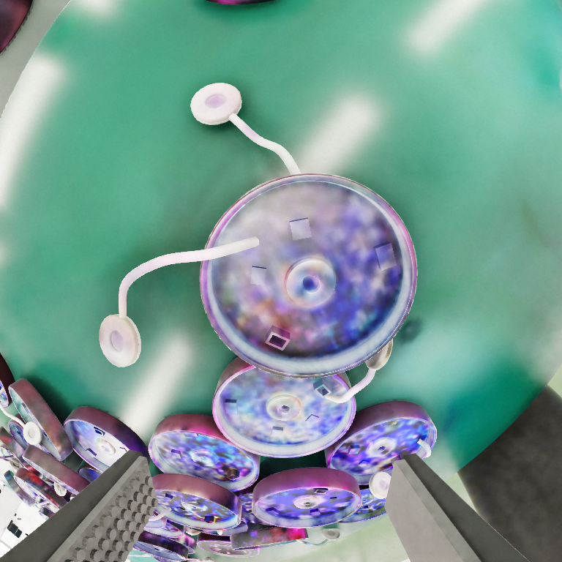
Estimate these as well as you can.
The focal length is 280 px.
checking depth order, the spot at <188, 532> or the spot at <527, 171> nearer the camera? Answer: The spot at <527, 171>
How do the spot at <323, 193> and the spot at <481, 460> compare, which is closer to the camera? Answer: The spot at <323, 193>
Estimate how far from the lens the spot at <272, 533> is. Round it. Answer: 14 centimetres
